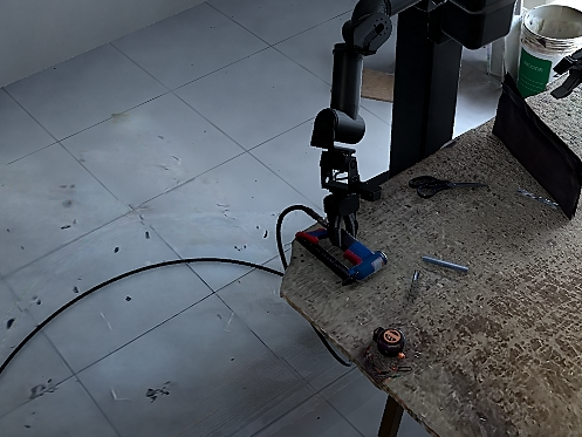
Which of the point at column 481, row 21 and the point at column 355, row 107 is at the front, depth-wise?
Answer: the point at column 355, row 107
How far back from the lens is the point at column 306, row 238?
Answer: 8 feet
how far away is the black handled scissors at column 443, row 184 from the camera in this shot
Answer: 9 feet
